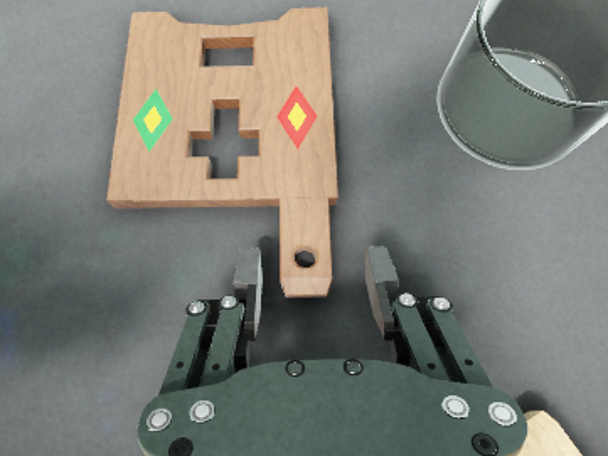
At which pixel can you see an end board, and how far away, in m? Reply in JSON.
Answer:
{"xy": [159, 142], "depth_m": 0.208}

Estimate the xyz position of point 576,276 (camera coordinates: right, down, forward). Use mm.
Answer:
(108, 18, 207)

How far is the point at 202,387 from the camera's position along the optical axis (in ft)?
0.424

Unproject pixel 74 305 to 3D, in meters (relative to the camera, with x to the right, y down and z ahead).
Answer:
(-0.093, 0.030, 0.199)

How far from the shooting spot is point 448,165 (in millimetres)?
219

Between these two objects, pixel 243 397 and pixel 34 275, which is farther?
pixel 34 275

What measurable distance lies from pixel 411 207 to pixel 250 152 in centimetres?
7.4

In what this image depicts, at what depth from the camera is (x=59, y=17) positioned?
9.32 inches

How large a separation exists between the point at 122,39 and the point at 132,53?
0.85 inches

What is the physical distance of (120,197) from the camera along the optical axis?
0.200 meters

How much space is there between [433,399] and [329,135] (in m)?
0.118

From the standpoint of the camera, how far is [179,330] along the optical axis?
0.648 ft

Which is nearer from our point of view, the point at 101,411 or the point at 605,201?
the point at 101,411

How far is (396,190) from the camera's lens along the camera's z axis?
215 mm

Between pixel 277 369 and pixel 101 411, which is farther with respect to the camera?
pixel 101 411

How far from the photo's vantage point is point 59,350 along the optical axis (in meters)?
0.194

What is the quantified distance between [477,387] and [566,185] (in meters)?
0.127

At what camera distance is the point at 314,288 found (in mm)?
194
